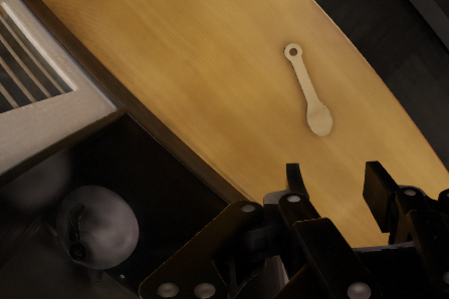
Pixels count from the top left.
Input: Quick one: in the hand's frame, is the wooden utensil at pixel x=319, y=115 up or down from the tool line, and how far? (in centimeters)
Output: down: 4.8
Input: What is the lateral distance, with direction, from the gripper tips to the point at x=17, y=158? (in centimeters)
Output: left: 23.4
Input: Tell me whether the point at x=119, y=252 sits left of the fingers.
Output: yes
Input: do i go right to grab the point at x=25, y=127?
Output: no
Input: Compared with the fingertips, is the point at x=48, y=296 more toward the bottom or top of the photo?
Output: bottom
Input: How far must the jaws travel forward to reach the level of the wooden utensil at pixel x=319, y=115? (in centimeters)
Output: 34.0
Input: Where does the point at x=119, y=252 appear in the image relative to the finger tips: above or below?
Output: below
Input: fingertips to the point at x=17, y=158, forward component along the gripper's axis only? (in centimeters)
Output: 3.9
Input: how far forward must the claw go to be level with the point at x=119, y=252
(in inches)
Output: 6.9
